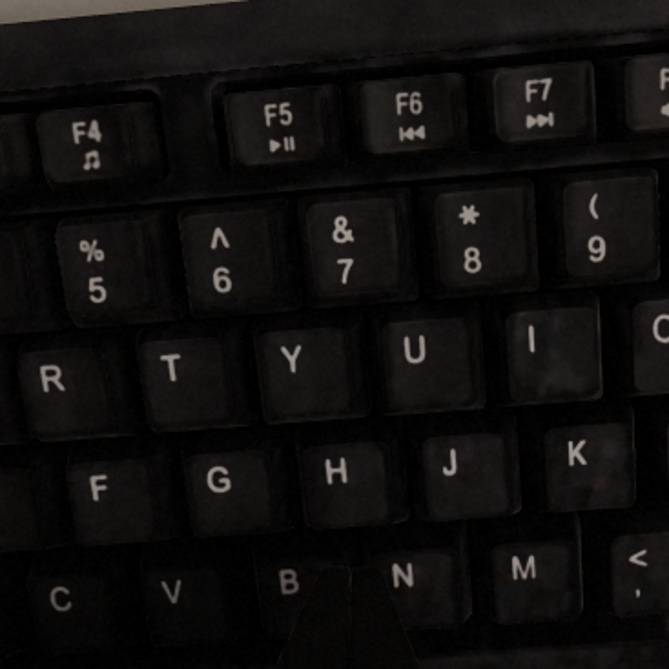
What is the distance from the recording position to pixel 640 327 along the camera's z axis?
120 mm

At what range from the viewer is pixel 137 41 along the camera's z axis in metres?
0.115

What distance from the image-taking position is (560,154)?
0.385ft

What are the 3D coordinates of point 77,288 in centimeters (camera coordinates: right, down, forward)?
(-3.9, -0.7, 12.5)

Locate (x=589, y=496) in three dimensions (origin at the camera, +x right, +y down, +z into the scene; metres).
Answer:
(0.041, 0.025, 0.129)

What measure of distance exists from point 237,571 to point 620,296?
0.078 m

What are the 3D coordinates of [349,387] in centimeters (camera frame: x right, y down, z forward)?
(0.2, 0.8, 12.6)

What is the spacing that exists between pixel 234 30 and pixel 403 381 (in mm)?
59

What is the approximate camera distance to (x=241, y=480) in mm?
133

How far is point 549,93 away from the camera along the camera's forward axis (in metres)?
0.111

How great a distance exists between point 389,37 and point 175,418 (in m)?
0.068

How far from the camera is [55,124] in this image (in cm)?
11.8

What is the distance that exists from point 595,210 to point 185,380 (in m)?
0.068

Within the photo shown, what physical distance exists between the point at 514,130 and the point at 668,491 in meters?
0.062

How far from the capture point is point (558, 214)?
0.383 feet

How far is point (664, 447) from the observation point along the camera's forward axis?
126mm

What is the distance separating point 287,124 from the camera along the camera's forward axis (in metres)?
0.115
